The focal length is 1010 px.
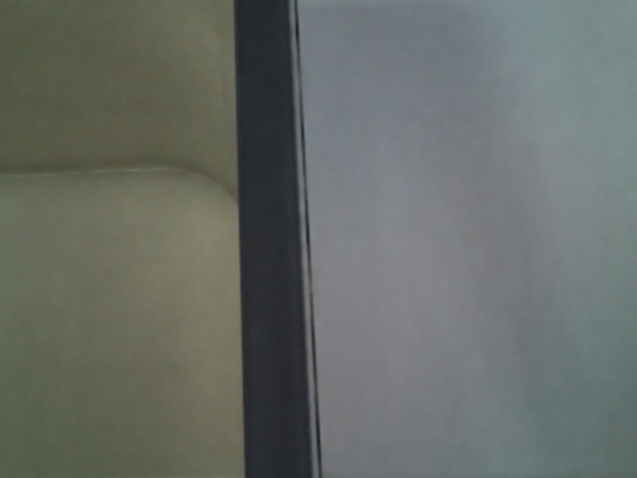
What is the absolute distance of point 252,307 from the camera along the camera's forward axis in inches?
4.37

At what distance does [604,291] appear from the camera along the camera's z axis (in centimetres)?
33.4

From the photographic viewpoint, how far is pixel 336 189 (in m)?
0.348

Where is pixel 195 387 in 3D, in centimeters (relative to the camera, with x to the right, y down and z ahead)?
(-3.9, 4.7, 31.9)

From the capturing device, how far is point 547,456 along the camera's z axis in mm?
314

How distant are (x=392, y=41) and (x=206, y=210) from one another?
94 mm

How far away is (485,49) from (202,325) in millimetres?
143

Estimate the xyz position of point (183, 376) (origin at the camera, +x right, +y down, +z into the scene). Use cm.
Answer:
(-4.3, 4.4, 32.0)

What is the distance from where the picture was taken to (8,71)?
29.4cm

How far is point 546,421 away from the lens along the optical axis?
12.52 inches

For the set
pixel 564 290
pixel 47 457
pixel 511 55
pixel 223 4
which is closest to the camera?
pixel 223 4

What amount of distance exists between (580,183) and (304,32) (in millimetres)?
112

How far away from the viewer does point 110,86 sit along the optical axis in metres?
0.303

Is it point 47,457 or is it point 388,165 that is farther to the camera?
point 388,165

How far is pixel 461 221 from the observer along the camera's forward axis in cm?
34.3

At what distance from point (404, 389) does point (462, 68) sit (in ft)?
0.392

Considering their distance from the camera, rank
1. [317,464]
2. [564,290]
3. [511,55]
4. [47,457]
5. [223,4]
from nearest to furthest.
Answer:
1. [317,464]
2. [223,4]
3. [47,457]
4. [564,290]
5. [511,55]

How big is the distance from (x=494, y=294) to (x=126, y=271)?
12.1 cm

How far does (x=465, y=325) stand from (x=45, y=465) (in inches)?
5.49

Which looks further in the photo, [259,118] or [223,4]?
[223,4]

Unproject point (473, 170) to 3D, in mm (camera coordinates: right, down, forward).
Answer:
(53, -23, 350)

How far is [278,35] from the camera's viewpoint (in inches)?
4.90

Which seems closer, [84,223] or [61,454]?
[61,454]
